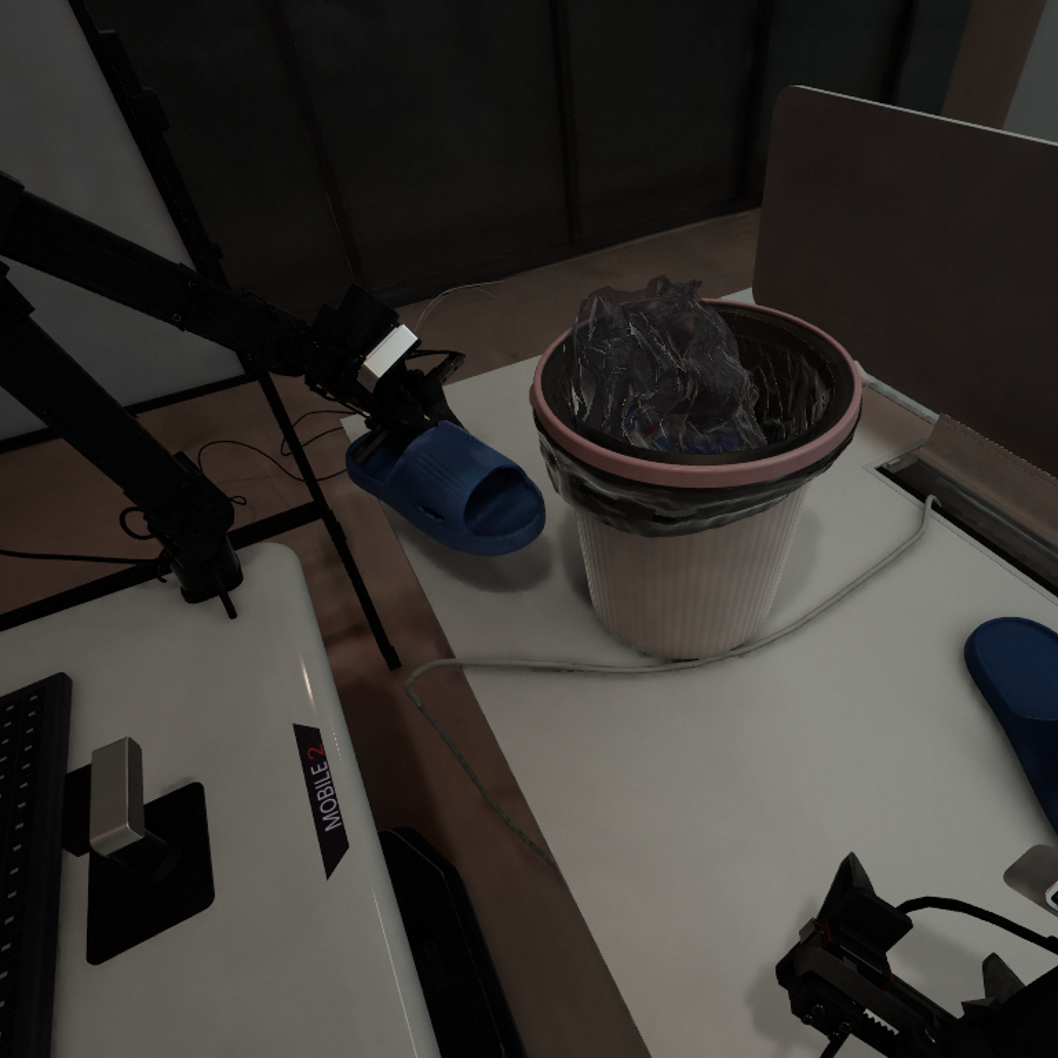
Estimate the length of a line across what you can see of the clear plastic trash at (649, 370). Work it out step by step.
True size ≈ 12.5 cm
Endpoints: (572, 383), (738, 356)
Size in the image = √((738 − 572)² + (383 − 356)²) = 168 px
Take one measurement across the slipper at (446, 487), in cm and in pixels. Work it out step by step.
True size ≈ 10.7 cm
Endpoints: (419, 528), (478, 439)
Size in the image = √((478 − 419)² + (528 − 439)²) = 107 px
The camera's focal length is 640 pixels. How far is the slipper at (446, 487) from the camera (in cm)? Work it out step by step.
Depth = focal length × true size ÷ size in the image = 640 × 10.7 ÷ 107 = 64.0 cm
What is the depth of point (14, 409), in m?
1.033
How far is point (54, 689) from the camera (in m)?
0.603
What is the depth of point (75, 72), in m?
0.852
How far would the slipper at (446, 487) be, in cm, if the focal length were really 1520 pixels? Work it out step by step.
Depth = focal length × true size ÷ size in the image = 1520 × 10.7 ÷ 107 = 152.0 cm
